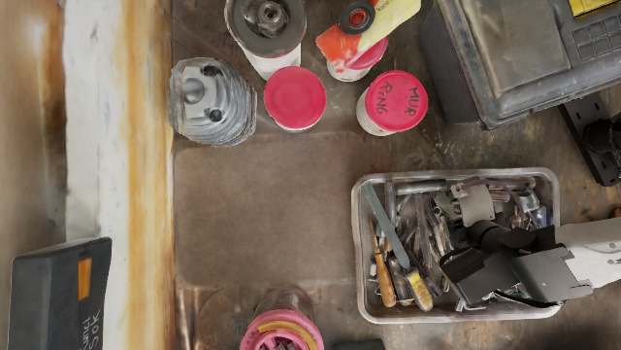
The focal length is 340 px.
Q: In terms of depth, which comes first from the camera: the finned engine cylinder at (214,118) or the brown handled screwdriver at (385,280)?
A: finned engine cylinder
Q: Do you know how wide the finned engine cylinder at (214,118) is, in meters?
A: 0.145
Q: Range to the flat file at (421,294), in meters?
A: 0.649
